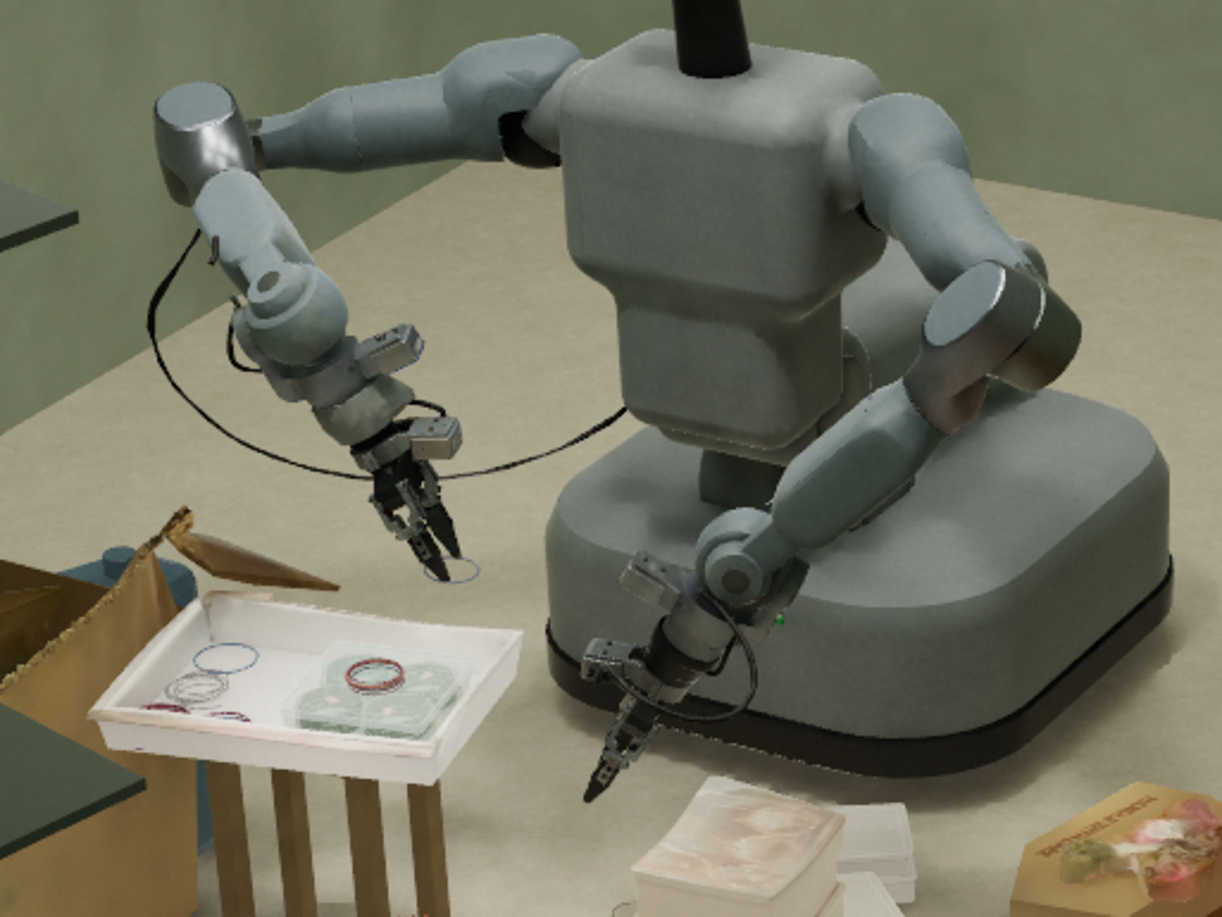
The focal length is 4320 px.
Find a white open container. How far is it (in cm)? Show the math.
Location: (291, 653)
Endpoints: (131, 664), (492, 706)
Size in the image = sqrt((492 - 131)^2 + (706 - 664)^2) = 363 px
Real size: about 35.2 cm
Depth = focal length * real size / size in the image = 4320 * 35.2 / 363 = 418.9 cm
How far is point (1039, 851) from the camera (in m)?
4.376
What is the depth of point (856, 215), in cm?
431.5
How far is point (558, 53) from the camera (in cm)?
438.8
